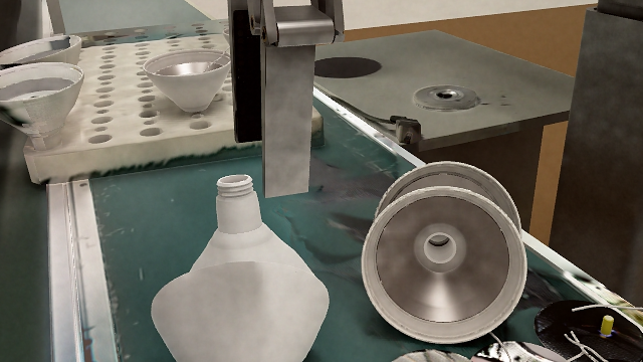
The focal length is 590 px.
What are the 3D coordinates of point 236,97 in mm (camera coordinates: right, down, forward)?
(-46, -45, 320)

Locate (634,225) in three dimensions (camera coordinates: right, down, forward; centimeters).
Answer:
(37.5, 5.4, 71.2)

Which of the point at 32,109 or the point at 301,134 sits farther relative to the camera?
the point at 32,109

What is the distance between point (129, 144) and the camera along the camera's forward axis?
72.2cm

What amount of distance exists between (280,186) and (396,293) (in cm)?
21.7

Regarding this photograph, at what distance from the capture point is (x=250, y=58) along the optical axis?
31.3 centimetres

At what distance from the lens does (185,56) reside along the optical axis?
850 millimetres

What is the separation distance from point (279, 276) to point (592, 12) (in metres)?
0.55

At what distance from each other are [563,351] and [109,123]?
2.018ft

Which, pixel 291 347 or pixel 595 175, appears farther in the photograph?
pixel 595 175

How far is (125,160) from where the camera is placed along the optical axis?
72.6 cm

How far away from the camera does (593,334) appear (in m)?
0.45

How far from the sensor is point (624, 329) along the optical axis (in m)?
0.45

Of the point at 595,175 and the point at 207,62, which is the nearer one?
the point at 595,175

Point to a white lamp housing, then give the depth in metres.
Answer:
[193,91], 0.771 metres

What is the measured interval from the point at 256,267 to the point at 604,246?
56.8 cm

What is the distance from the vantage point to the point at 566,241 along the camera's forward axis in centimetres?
82.2

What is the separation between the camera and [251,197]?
0.45m
